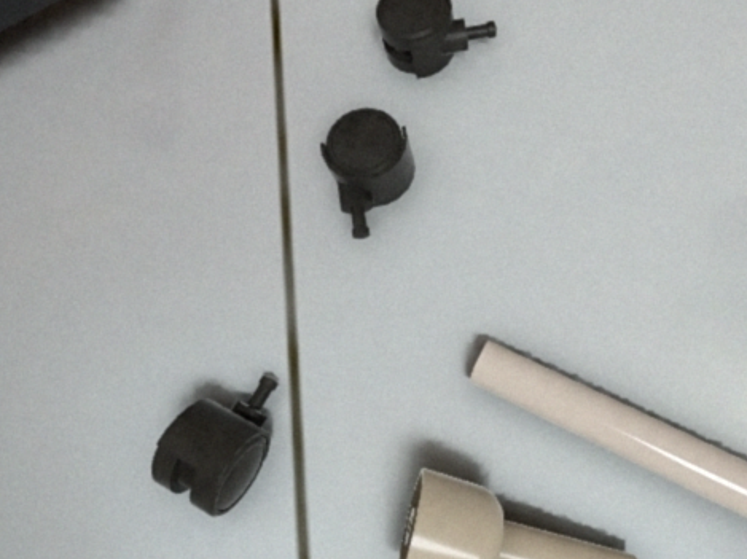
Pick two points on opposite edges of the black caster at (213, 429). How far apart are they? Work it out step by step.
True size: about 4.0 cm
Edge pixels: (183, 410), (264, 460)
Apparent size = sqrt((264 - 183)^2 + (460 - 410)^2) = 95 px
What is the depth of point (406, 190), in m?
0.290
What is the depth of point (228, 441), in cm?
23.1
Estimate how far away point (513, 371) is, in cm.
24.3
